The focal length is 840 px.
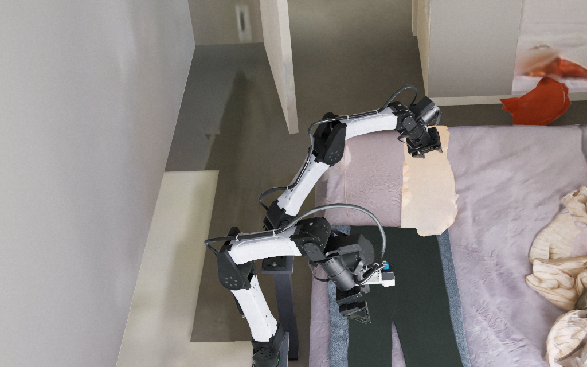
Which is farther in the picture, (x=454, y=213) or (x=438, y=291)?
(x=454, y=213)

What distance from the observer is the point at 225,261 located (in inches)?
77.58

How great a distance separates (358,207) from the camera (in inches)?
75.16

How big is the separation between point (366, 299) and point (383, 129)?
0.502m

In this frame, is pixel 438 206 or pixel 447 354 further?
pixel 438 206

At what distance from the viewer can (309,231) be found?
1.872m

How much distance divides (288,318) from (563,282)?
901 mm

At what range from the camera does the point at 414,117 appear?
251.4 centimetres

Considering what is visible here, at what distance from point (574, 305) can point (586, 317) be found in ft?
0.761

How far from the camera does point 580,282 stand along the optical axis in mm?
2346

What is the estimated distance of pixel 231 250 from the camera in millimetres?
1961

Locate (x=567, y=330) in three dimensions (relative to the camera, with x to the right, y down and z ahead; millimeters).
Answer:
(693, 370, 2129)

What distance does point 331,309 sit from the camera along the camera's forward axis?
2399 mm

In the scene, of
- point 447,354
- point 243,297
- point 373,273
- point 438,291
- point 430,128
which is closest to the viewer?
point 373,273

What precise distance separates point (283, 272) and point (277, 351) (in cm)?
41.9

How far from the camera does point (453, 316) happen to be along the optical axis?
236.9 cm

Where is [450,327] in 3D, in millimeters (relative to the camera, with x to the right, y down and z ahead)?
(434, 399, 2335)
